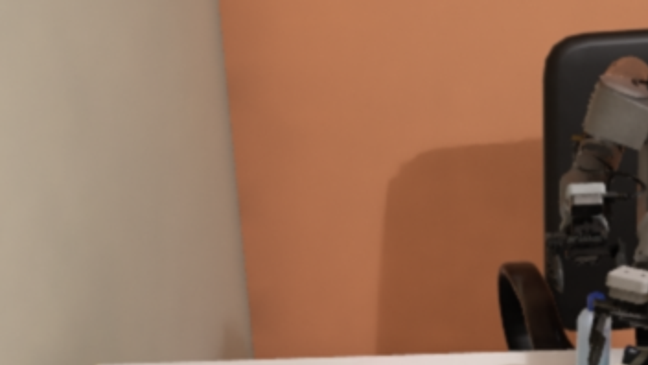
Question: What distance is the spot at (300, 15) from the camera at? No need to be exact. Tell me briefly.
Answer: Around 290 cm.

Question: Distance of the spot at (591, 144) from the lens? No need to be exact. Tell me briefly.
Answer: 176 cm from the camera.

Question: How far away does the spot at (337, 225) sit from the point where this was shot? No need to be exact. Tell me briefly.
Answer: 306 cm from the camera.

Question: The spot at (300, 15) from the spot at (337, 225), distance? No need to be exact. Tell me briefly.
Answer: Close to 52 cm.

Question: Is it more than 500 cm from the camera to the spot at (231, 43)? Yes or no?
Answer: no

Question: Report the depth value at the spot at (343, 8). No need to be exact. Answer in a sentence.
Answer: It's roughly 289 cm from the lens.

